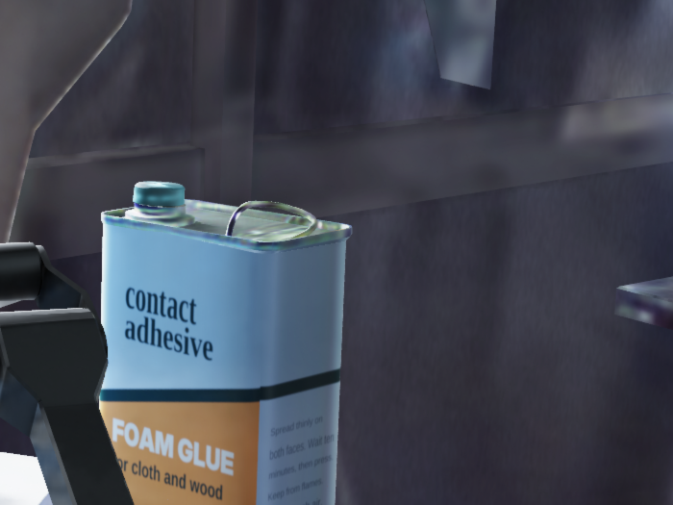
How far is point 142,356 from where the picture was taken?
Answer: Somewhere near 1.72 metres.
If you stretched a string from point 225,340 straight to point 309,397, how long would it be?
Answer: Looks like 0.08 metres.
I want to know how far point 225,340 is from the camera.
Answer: The depth is 1.67 metres.
